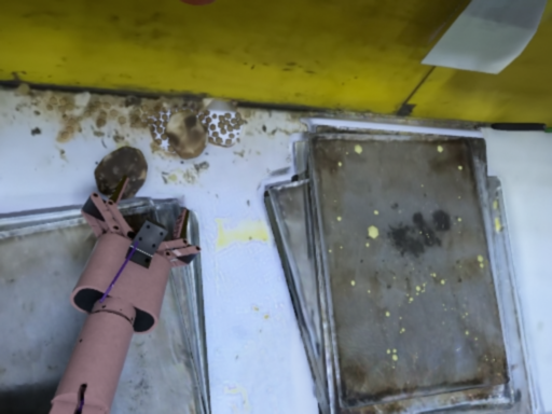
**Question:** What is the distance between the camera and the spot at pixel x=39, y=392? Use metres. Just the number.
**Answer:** 0.648

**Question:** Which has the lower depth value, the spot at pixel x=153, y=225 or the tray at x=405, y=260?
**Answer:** spot at pixel x=153, y=225

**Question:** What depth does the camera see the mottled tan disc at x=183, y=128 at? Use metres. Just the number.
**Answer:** 0.825

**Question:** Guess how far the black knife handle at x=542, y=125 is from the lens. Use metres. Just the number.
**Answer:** 0.907

